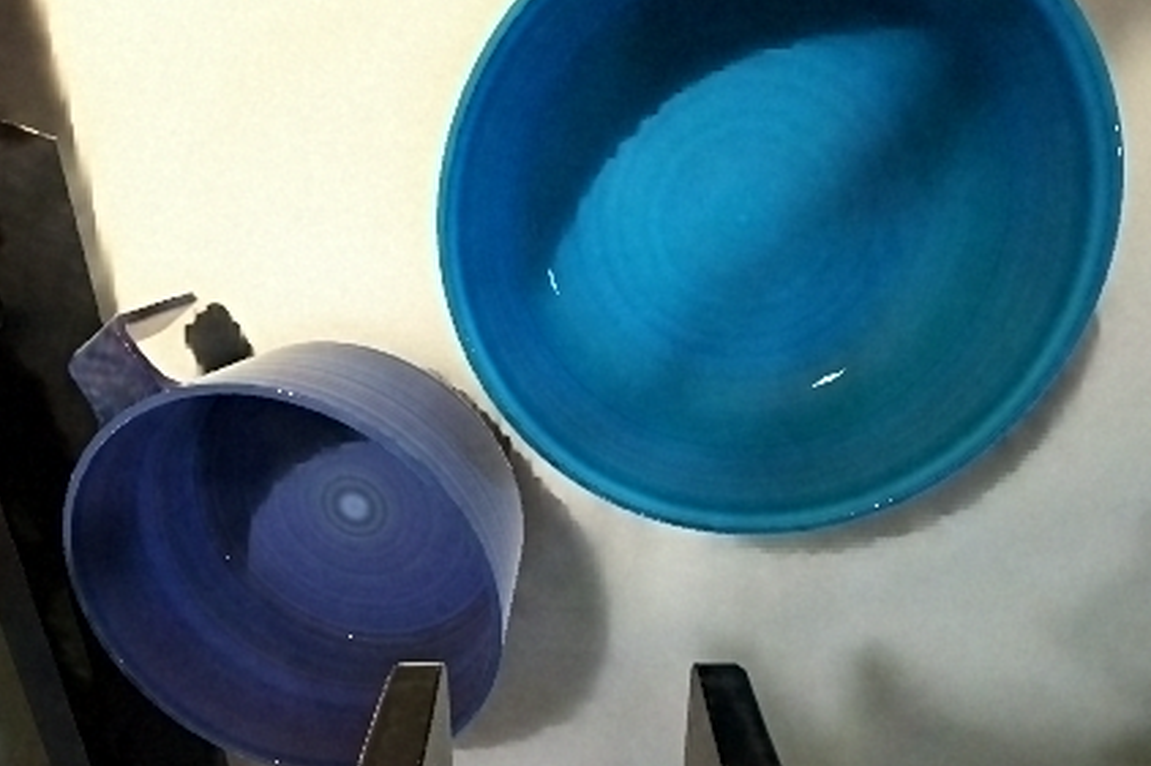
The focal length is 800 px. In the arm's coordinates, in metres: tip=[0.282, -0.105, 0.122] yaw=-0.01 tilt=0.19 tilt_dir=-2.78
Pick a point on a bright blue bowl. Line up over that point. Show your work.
Bright blue bowl: at (835, 178)
Where the gripper would land: (612, 497)
Error right in the picture ~ 0.041 m
Error up in the picture ~ 0.060 m
Picture right, in the arm's axes = (cos(yaw), sin(yaw)) = (cos(-0.01), sin(-0.01)) = (1.000, -0.010)
Picture up, in the arm's axes = (-sin(yaw), cos(yaw)) = (0.010, 1.000)
Move = error right * picture right + error up * picture up = 0.041 * (1.000, -0.010) + 0.060 * (0.010, 1.000) = (0.042, 0.060) m
New position = tip + move = (0.282, -0.105) + (0.042, 0.060) = (0.324, -0.045) m
Length of the move = sqrt(0.042**2 + 0.060**2) = 0.073 m
Lined up before the move (within 0.02 m)? 0.073 >= 0.02, so no
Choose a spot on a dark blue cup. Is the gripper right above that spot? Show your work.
Dark blue cup: at (336, 500)
Where the gripper would land: (612, 497)
Error right in the picture ~ -0.082 m
Error up in the picture ~ -0.030 m
Picture right, in the arm's axes = (cos(yaw), sin(yaw)) = (cos(-0.01), sin(-0.01)) = (1.000, -0.010)
Picture up, in the arm's axes = (-sin(yaw), cos(yaw)) = (0.010, 1.000)
Move = error right * picture right + error up * picture up = -0.082 * (1.000, -0.010) + (-0.030) * (0.010, 1.000) = (-0.082, -0.029) m
New position = tip + move = (0.282, -0.105) + (-0.082, -0.029) = (0.200, -0.134) m
Length of the move = sqrt((-0.082)**2 + (-0.029)**2) = 0.087 m
Lined up (within 0.02 m)? 0.087 >= 0.02, so no
